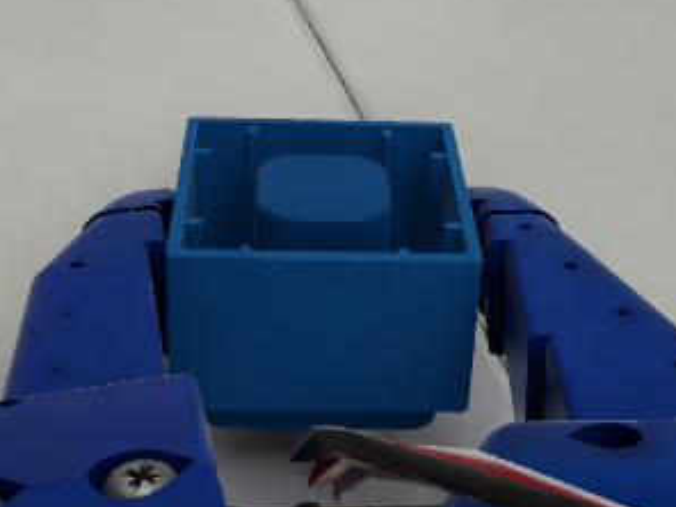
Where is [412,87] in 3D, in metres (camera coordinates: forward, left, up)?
(0.215, -0.012, 0.026)

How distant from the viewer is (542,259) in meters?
0.134

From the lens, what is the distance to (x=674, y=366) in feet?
0.378

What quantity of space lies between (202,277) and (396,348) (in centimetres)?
2.2

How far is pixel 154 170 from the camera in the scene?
0.662 feet

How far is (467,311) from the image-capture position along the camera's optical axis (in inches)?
5.50

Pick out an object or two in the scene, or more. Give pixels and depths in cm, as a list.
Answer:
- blue block (272, 288): 13.8 cm

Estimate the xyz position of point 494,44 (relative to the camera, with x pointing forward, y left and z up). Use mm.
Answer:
(222, -26, 35)

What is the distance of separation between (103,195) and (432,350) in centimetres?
7.4

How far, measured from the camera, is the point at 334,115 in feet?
0.690

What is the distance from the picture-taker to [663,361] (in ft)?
0.381

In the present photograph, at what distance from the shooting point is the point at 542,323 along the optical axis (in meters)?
0.123

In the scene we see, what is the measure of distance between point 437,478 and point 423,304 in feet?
0.244

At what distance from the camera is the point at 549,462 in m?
0.083
